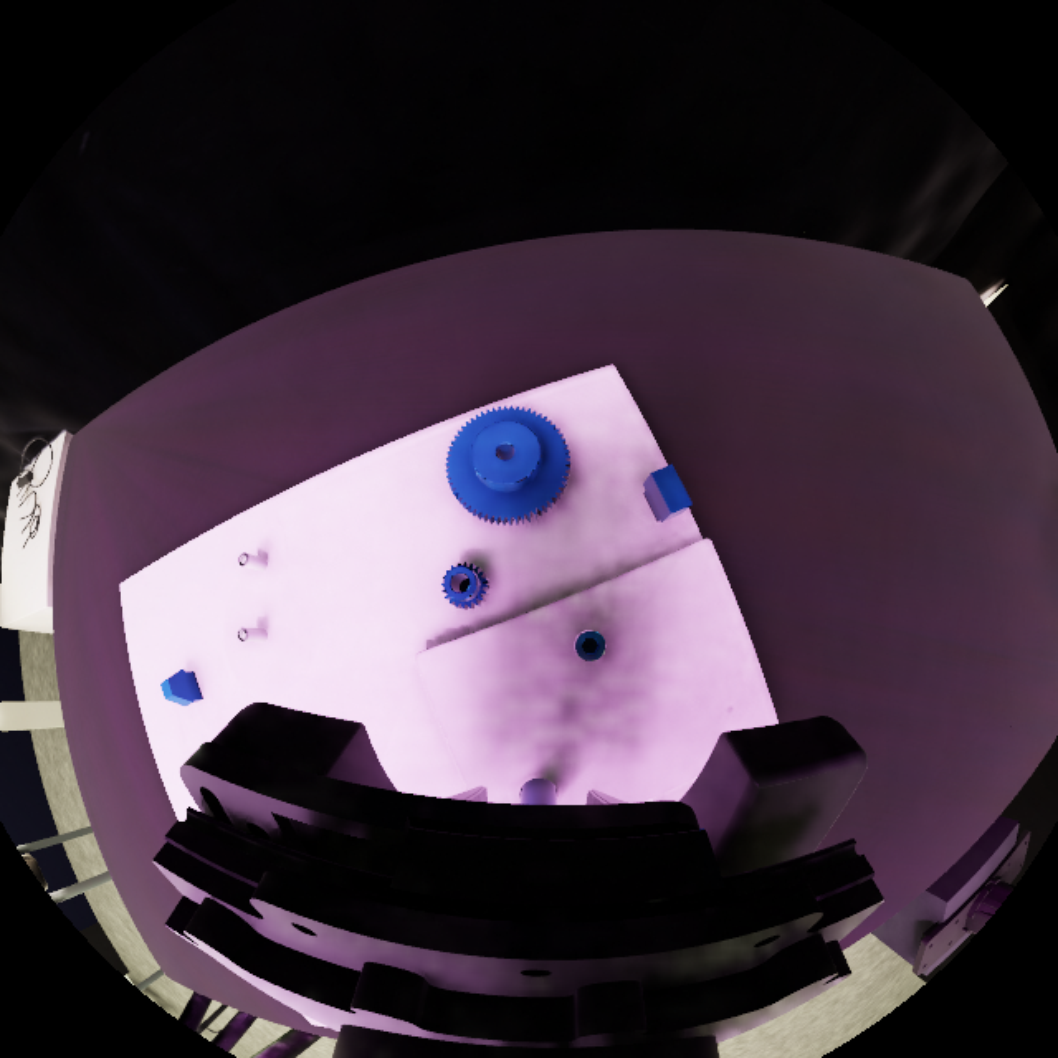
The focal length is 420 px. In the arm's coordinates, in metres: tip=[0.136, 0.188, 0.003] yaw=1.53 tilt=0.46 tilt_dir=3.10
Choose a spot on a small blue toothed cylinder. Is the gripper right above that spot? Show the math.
Small blue toothed cylinder: at (452, 589)
Spot straight below the gripper: (537, 770)
Error right in the image: about -0.039 m
Error up in the image: about 0.081 m
Image right, in the arm's axes = (cos(yaw), sin(yaw)) = (cos(1.53), sin(1.53)) = (0.041, 0.999)
Image up, in the arm's axes = (-sin(yaw), cos(yaw)) = (-0.999, 0.041)
Move = error right * image right + error up * image up = -0.039 * (0.041, 0.999) + 0.081 * (-0.999, 0.041) = (-0.083, -0.036) m
New position = tip + move = (0.136, 0.188) + (-0.083, -0.036) = (0.053, 0.152) m
Length of the move = sqrt((-0.083)^2 + (-0.036)^2) = 0.090 m
Lined up (within 0.02 m)? 0.090 >= 0.02, so no
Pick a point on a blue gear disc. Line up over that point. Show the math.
Blue gear disc: at (518, 486)
Spot straight below the gripper: (537, 770)
Error right in the image: about -0.012 m
Error up in the image: about 0.132 m
Image right, in the arm's axes = (cos(yaw), sin(yaw)) = (cos(1.53), sin(1.53)) = (0.041, 0.999)
Image up, in the arm's axes = (-sin(yaw), cos(yaw)) = (-0.999, 0.041)
Move = error right * image right + error up * image up = -0.012 * (0.041, 0.999) + 0.132 * (-0.999, 0.041) = (-0.132, -0.007) m
New position = tip + move = (0.136, 0.188) + (-0.132, -0.007) = (0.004, 0.181) m
Length of the move = sqrt((-0.132)^2 + (-0.007)^2) = 0.132 m
Lined up to begin with (within 0.02 m)? 0.132 >= 0.02, so no
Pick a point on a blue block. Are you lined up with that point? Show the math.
Blue block: at (658, 483)
Spot straight below the gripper: (537, 770)
Error right in the image: about 0.051 m
Error up in the image: about 0.130 m
Image right, in the arm's axes = (cos(yaw), sin(yaw)) = (cos(1.53), sin(1.53)) = (0.041, 0.999)
Image up, in the arm's axes = (-sin(yaw), cos(yaw)) = (-0.999, 0.041)
Move = error right * image right + error up * image up = 0.051 * (0.041, 0.999) + 0.130 * (-0.999, 0.041) = (-0.128, 0.056) m
New position = tip + move = (0.136, 0.188) + (-0.128, 0.056) = (0.008, 0.244) m
Length of the move = sqrt((-0.128)^2 + 0.056^2) = 0.140 m
Lined up (within 0.02 m)? 0.140 >= 0.02, so no
